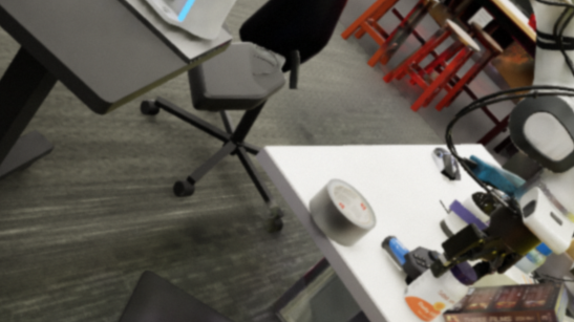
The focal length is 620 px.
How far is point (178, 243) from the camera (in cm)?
189.9
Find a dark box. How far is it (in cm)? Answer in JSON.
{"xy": [544, 300], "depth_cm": 98.4}
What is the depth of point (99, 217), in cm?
175.9
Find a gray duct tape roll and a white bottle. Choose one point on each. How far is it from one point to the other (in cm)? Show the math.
Gray duct tape roll: at (344, 228), depth ≈ 96.5 cm
White bottle: at (433, 301), depth ≈ 95.7 cm
Difference across the image ≈ 17.6 cm
Depth difference = 96.5 − 95.7 = 0.8 cm
Total distance = √(difference across the image² + depth difference²) = √(17.6² + 0.8²) = 17.6 cm
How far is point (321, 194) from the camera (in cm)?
99.0
